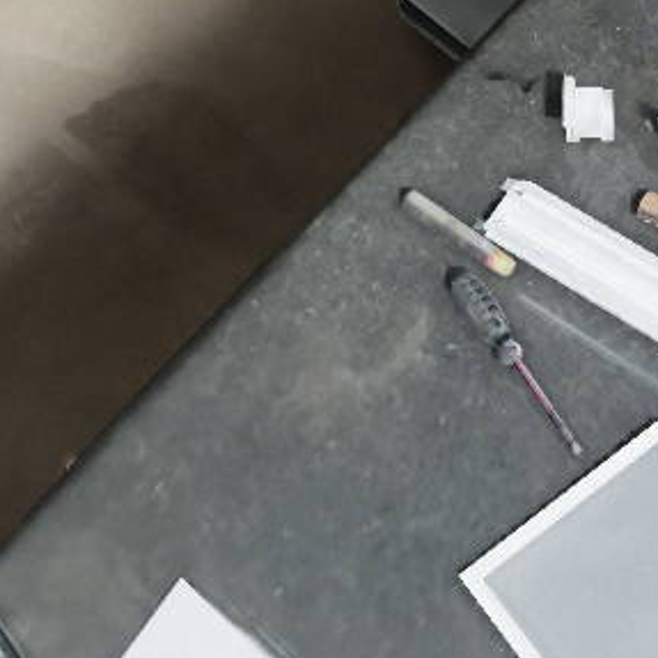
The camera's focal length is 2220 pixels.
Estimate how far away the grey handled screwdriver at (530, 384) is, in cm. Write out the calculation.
True span ≈ 21.9 cm
Endpoints: (458, 275), (579, 457)
Span in pixels = √((579 - 458)² + (457 - 275)²) = 219 px
Depth = focal length × true span / span in pixels = 2220 × 21.9 / 219 = 222.0 cm
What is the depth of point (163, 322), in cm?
333.1
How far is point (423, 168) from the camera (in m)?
2.369
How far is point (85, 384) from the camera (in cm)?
331.2
